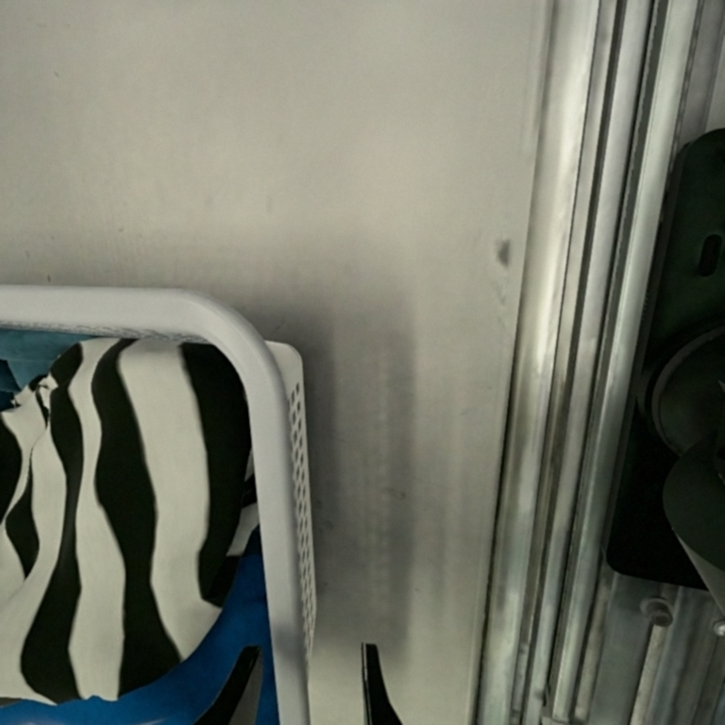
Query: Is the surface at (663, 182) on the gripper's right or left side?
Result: right
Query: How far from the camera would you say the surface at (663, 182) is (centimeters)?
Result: 16.5 cm
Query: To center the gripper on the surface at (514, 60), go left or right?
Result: right
